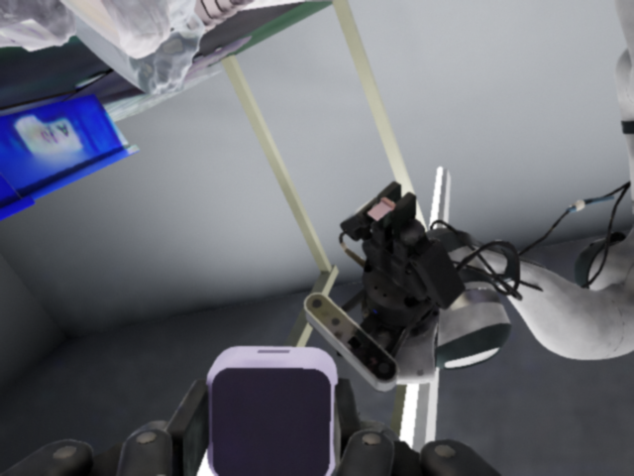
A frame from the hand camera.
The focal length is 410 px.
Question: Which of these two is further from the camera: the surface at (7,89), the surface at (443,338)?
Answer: surface at (7,89)

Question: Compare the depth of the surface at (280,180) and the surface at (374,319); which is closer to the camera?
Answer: surface at (374,319)

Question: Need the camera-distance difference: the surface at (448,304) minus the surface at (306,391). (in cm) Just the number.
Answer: 20.0

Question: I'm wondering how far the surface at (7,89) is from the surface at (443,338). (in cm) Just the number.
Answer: 74.8

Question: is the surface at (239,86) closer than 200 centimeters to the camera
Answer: Yes.

